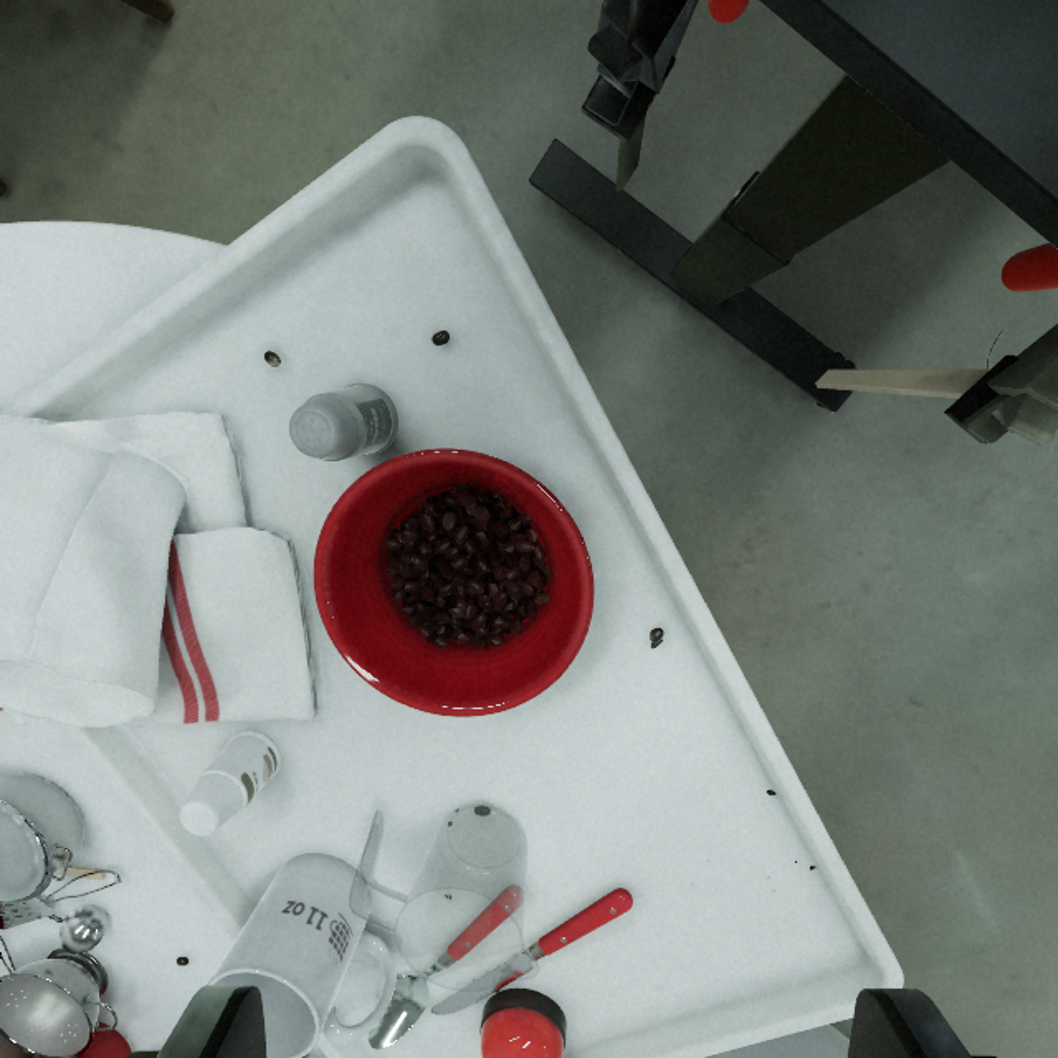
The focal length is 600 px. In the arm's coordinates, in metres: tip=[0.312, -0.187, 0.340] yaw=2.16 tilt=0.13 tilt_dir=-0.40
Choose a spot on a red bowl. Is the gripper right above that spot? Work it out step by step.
Red bowl: at (351, 548)
Spot straight below the gripper: (587, 503)
Error right in the picture ≈ -0.140 m
Error up in the picture ≈ -0.021 m
Picture right, in the arm's axes = (cos(yaw), sin(yaw)) = (cos(2.16), sin(2.16)) = (-0.556, 0.831)
Picture up, in the arm's axes = (-sin(yaw), cos(yaw)) = (-0.831, -0.556)
Move = error right × picture right + error up × picture up = -0.140 × (-0.556, 0.831) + (-0.021) × (-0.831, -0.556) = (0.095, -0.105) m
New position = tip + move = (0.312, -0.187) + (0.095, -0.105) = (0.407, -0.292) m
Length of the move = √(0.095² + (-0.105)²) = 0.142 m
Lined up (within 0.02 m)? 0.142 ≥ 0.02, so no
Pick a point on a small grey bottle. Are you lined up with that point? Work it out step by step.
Small grey bottle: at (354, 430)
Spot straight below the gripper: (587, 503)
Error right in the picture ≈ -0.125 m
Error up in the picture ≈ 0.051 m
Picture right, in the arm's axes = (cos(yaw), sin(yaw)) = (cos(2.16), sin(2.16)) = (-0.556, 0.831)
Picture up, in the arm's axes = (-sin(yaw), cos(yaw)) = (-0.831, -0.556)
Move = error right × picture right + error up × picture up = -0.125 × (-0.556, 0.831) + 0.051 × (-0.831, -0.556) = (0.027, -0.132) m
New position = tip + move = (0.312, -0.187) + (0.027, -0.132) = (0.339, -0.319) m
Length of the move = √(0.027² + (-0.132)²) = 0.135 m
Lined up (within 0.02 m)? 0.135 ≥ 0.02, so no
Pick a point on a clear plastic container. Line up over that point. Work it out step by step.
Clear plastic container: at (460, 873)
Spot straight below the gripper: (587, 503)
Error right in the picture ≈ -0.073 m
Error up in the picture ≈ -0.219 m
Picture right, in the arm's axes = (cos(yaw), sin(yaw)) = (cos(2.16), sin(2.16)) = (-0.556, 0.831)
Picture up, in the arm's axes = (-sin(yaw), cos(yaw)) = (-0.831, -0.556)
Move = error right × picture right + error up × picture up = -0.073 × (-0.556, 0.831) + (-0.219) × (-0.831, -0.556) = (0.223, 0.061) m
New position = tip + move = (0.312, -0.187) + (0.223, 0.061) = (0.535, -0.126) m
Length of the move = √(0.223² + 0.061²) = 0.231 m
Lined up before moving (within 0.02 m)? 0.231 ≥ 0.02, so no
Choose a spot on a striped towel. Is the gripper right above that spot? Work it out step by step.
Striped towel: at (219, 650)
Spot straight below the gripper: (587, 503)
Error right in the picture ≈ -0.248 m
Error up in the picture ≈ -0.103 m
Picture right, in the arm's axes = (cos(yaw), sin(yaw)) = (cos(2.16), sin(2.16)) = (-0.556, 0.831)
Picture up, in the arm's axes = (-sin(yaw), cos(yaw)) = (-0.831, -0.556)
Move = error right × picture right + error up × picture up = -0.248 × (-0.556, 0.831) + (-0.103) × (-0.831, -0.556) = (0.223, -0.149) m
New position = tip + move = (0.312, -0.187) + (0.223, -0.149) = (0.535, -0.336) m
Length of the move = √(0.223² + (-0.149)²) = 0.268 m
Lined up (within 0.02 m)? 0.268 ≥ 0.02, so no
